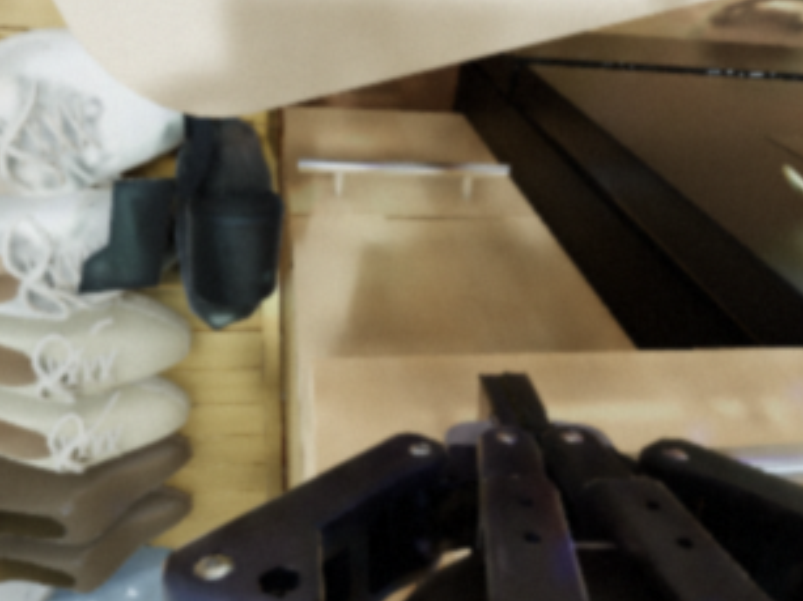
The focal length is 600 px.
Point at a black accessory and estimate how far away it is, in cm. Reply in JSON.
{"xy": [213, 233], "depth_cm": 36.4}
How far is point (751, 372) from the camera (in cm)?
26.3
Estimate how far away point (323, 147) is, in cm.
65.0
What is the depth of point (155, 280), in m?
0.405
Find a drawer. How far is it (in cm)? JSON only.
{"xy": [343, 163], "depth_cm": 53.9}
